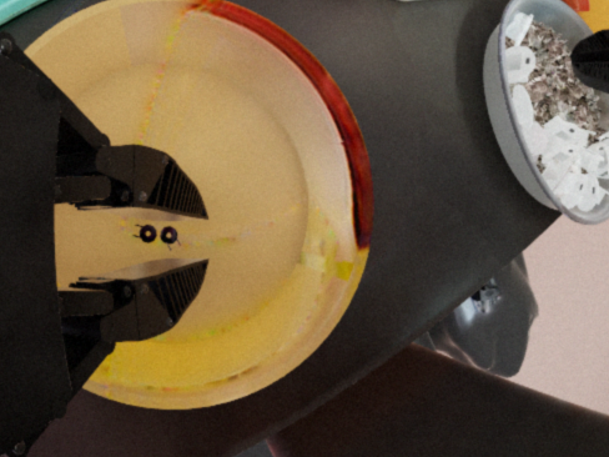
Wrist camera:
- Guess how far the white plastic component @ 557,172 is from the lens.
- 26.7 centimetres from the camera.
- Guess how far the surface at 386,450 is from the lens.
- 22.4 centimetres from the camera.
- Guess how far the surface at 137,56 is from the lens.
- 19.2 centimetres from the camera.
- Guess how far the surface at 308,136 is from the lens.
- 21.6 centimetres from the camera.
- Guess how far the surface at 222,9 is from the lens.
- 16.7 centimetres from the camera.
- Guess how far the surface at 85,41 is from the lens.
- 15.9 centimetres from the camera.
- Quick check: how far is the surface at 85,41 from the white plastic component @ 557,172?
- It's about 34.5 centimetres.
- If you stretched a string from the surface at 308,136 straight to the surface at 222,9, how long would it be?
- Around 8.7 centimetres, point to point.
